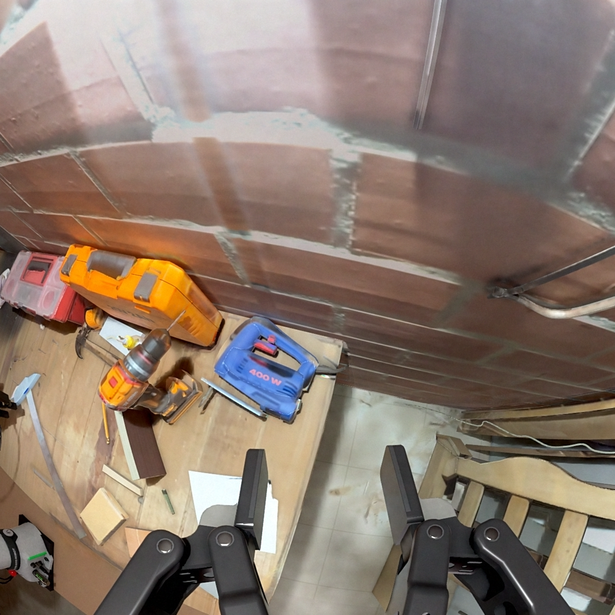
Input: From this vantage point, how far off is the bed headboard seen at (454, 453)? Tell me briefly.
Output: Around 0.993 meters.
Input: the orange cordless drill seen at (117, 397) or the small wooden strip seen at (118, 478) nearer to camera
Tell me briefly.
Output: The orange cordless drill, I think.
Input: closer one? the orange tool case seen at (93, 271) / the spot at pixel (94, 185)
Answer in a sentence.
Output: That's the spot at pixel (94, 185).
